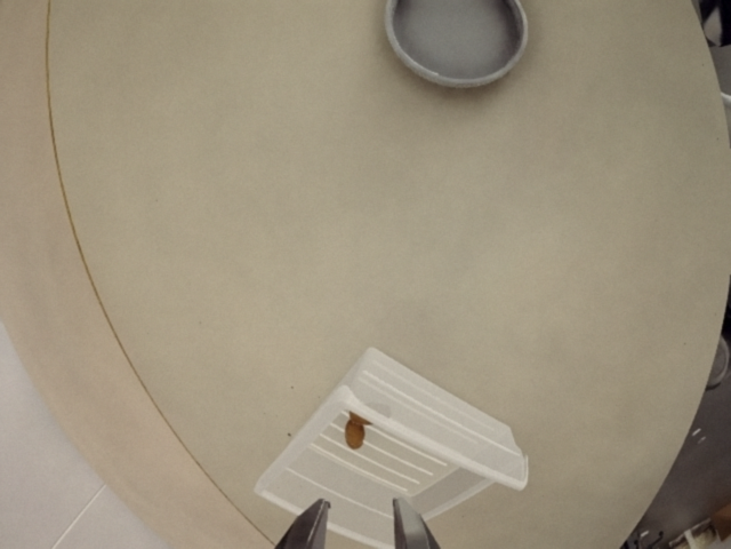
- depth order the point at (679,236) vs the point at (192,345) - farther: The point at (192,345).
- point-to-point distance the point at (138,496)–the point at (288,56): 0.57 m.
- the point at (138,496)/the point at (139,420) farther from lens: The point at (138,496).
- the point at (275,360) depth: 0.16 m.
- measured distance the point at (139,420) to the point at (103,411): 0.07 m.
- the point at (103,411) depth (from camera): 0.23 m.
